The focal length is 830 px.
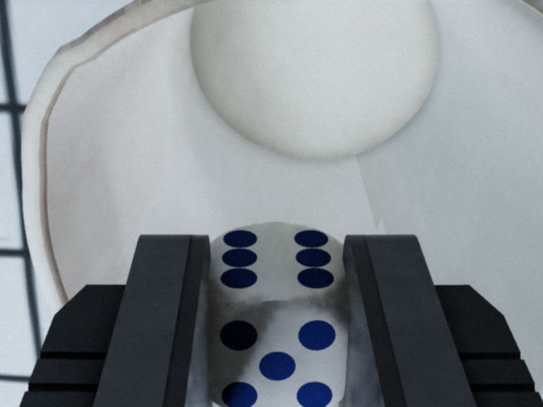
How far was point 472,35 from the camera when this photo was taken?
0.475ft

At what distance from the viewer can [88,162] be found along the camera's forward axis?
0.113 meters

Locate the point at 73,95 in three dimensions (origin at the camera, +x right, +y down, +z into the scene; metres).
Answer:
(-0.024, -0.013, 0.100)

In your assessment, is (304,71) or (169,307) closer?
(169,307)

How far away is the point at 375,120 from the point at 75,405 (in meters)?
0.122

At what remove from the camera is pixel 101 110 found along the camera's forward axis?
0.114 m

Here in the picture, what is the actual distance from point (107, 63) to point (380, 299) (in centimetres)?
5.3

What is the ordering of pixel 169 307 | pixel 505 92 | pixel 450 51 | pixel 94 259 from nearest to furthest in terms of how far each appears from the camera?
pixel 169 307 → pixel 94 259 → pixel 505 92 → pixel 450 51

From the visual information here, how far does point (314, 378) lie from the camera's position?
0.278 feet

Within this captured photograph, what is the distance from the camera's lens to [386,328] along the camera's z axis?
68mm

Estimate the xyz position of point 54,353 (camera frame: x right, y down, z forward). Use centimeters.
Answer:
(-1.9, 1.3, 7.1)

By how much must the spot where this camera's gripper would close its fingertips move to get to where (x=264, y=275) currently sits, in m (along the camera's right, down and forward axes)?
(-0.001, -0.008, 0.001)

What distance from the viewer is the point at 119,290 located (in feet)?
0.261

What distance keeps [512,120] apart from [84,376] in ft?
0.300

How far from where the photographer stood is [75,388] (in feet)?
0.223

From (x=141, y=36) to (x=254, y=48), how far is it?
55 millimetres

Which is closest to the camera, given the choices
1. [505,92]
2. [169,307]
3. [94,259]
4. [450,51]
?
[169,307]

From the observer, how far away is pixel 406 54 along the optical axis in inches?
6.70

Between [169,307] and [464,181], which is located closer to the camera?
[169,307]

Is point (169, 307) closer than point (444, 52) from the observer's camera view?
Yes

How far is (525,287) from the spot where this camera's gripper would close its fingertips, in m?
0.056

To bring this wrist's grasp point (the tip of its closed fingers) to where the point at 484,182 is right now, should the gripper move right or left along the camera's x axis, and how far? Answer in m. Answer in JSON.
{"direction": "right", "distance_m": 0.036}

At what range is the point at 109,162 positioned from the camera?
12.2 cm

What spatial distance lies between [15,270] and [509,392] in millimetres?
154

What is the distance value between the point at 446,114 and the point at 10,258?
0.350 ft

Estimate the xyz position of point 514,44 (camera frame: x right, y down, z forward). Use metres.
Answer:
(0.036, -0.023, 0.123)
